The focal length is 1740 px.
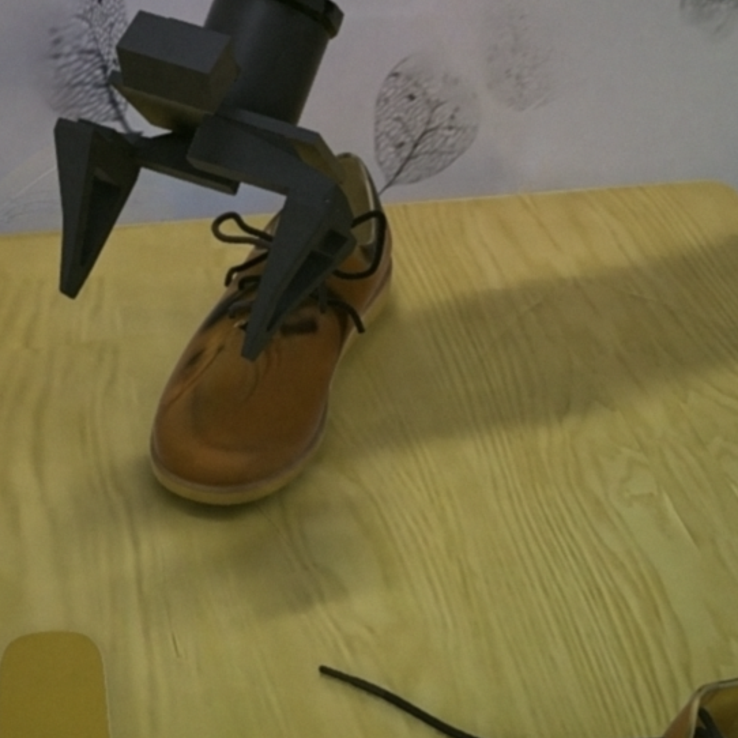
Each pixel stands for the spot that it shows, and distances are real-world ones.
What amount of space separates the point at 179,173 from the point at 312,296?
0.181m

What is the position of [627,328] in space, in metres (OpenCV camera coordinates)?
(0.164, -0.026, 1.109)

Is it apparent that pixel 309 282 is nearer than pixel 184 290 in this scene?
Yes

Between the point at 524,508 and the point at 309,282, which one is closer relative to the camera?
the point at 309,282

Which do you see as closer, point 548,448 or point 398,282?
point 548,448

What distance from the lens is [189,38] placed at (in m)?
0.712

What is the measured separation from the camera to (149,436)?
996 millimetres

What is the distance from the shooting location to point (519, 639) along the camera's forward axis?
0.880 meters

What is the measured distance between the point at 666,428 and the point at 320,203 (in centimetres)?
34.9

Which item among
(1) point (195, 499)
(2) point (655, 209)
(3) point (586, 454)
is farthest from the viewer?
(2) point (655, 209)

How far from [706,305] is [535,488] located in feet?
0.753

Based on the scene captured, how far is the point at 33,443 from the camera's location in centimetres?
98.6

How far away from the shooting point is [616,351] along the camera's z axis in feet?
3.567

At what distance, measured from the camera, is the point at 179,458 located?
928 millimetres

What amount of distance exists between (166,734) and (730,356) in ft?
1.501

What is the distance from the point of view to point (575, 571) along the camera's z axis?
3.028 feet

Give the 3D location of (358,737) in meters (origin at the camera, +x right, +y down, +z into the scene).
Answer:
(-0.005, 0.173, 0.822)

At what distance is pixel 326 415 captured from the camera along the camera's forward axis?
1.004 m

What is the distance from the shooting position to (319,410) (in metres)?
0.981

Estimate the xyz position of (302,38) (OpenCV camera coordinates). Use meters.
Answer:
(-0.030, -0.150, 0.791)

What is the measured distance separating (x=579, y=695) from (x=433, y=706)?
0.072 meters

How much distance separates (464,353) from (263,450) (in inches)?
7.55

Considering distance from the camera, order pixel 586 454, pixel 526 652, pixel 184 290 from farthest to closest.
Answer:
pixel 184 290, pixel 586 454, pixel 526 652
